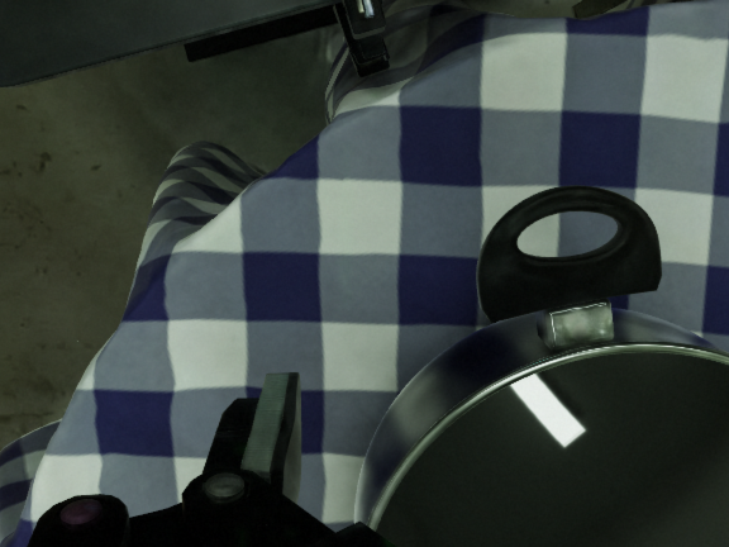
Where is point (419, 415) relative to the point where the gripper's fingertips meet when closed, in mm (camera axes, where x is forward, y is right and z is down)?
(198, -4, 43)

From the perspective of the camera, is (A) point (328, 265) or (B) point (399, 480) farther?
(A) point (328, 265)

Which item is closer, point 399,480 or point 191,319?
point 399,480

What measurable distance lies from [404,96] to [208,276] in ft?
0.477

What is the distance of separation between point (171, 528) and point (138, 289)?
35.6 cm

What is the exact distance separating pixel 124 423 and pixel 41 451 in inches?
8.21

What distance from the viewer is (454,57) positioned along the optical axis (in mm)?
425

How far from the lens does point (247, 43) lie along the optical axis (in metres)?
1.025

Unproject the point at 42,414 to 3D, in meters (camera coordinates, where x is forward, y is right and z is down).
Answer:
(1.219, -0.512, 0.224)

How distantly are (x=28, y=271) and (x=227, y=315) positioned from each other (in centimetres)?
85.6

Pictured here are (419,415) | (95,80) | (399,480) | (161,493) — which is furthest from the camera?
(95,80)

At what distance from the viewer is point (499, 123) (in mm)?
421

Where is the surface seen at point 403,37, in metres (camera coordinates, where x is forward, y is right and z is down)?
(0.501, 0.025, -0.152)

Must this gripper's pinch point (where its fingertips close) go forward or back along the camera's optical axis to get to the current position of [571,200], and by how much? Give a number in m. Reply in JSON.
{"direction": "forward", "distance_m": 0.150}

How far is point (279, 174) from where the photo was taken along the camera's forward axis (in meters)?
0.421

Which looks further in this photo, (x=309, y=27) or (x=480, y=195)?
(x=309, y=27)

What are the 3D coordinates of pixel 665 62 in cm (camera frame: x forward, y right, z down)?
(41.8, 16.0, -11.2)

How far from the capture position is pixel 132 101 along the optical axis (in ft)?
3.703

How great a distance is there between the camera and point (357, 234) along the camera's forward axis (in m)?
0.430

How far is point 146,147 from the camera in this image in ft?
3.749

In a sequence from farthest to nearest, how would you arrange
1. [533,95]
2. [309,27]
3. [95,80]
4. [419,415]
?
[95,80] → [309,27] → [533,95] → [419,415]

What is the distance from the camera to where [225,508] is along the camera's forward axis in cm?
10.5

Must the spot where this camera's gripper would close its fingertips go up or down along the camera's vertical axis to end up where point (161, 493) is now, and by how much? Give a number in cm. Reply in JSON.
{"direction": "down", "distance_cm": 10.6}

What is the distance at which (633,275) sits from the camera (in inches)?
13.23

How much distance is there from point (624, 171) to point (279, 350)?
0.707 feet

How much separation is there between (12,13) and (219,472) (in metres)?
0.363

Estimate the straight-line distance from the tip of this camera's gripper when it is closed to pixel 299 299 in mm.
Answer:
276
